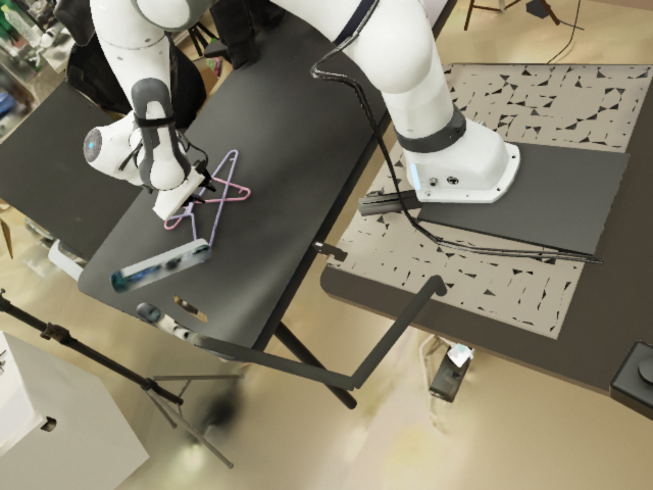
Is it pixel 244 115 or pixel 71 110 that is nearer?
pixel 244 115

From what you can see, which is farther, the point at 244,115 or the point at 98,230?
the point at 98,230

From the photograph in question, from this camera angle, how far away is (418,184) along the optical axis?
988 mm

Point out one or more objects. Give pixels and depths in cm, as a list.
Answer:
- black hanging rod [151, 385]: 156.5 cm

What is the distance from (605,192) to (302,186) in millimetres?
685

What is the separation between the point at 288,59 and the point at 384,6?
101.5 cm

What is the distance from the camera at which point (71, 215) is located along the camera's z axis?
171.7 centimetres

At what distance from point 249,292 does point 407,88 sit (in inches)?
24.04

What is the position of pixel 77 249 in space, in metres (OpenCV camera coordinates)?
(-0.861, 0.016, 1.721)

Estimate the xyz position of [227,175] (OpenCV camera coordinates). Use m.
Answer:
(-0.285, -0.200, 1.428)

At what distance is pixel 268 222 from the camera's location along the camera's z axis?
1248mm

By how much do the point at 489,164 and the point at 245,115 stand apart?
894mm

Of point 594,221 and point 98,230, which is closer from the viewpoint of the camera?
point 594,221

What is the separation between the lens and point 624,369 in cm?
67.8

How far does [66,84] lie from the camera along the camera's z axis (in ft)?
5.689

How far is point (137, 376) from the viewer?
59.99 inches

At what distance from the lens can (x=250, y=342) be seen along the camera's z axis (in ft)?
3.489

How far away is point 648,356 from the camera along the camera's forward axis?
651 millimetres
